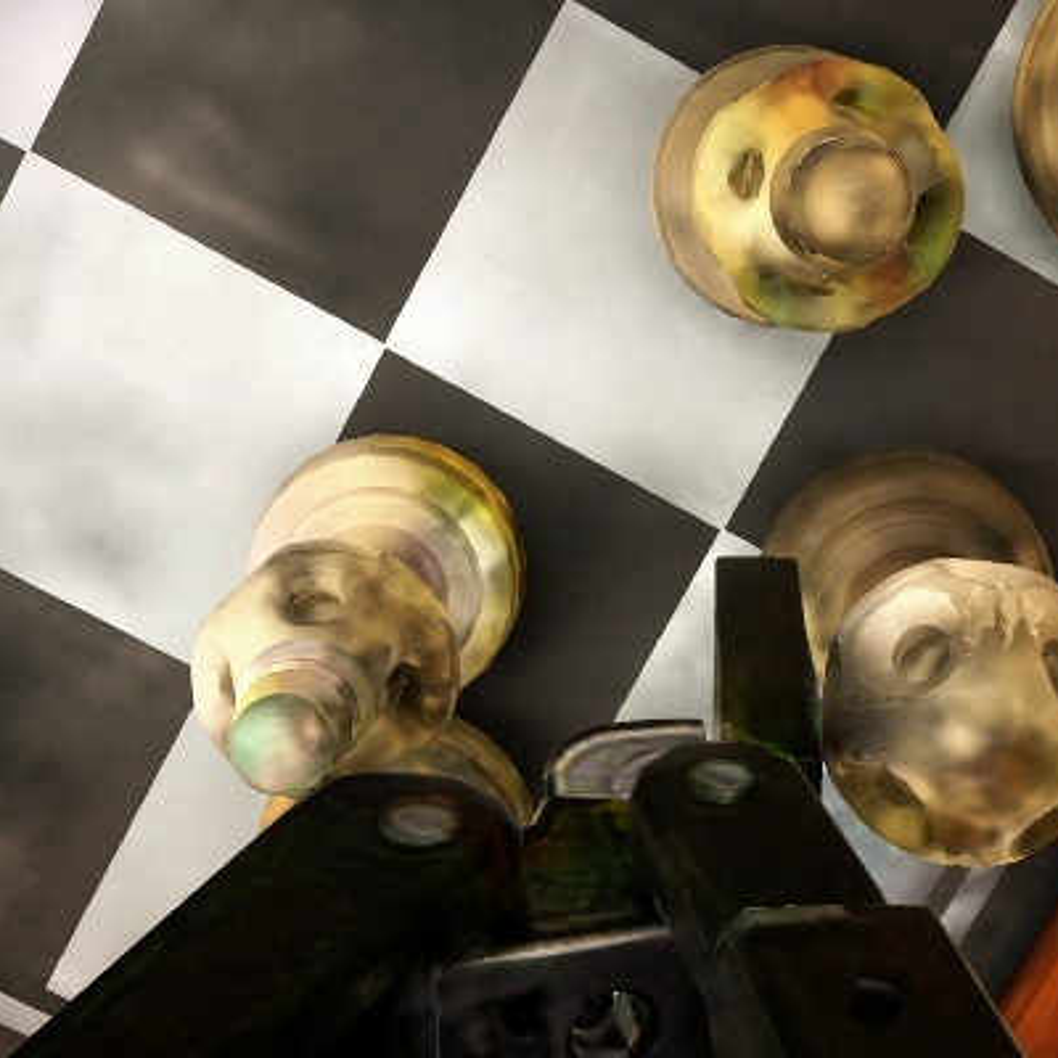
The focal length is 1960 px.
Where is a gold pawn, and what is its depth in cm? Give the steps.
Position in the image: (786, 226)
Endpoints: (767, 327), (845, 55)
Size in pixels = √((845 − 767)² + (327 − 55)²) = 283 px
Actual size ≈ 2.2 cm
Depth = focal length × actual size ÷ size in pixels = 1960 × 2.2 ÷ 283 = 15.2 cm
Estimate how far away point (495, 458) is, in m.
0.20
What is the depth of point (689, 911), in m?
0.11
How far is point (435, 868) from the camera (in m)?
0.11
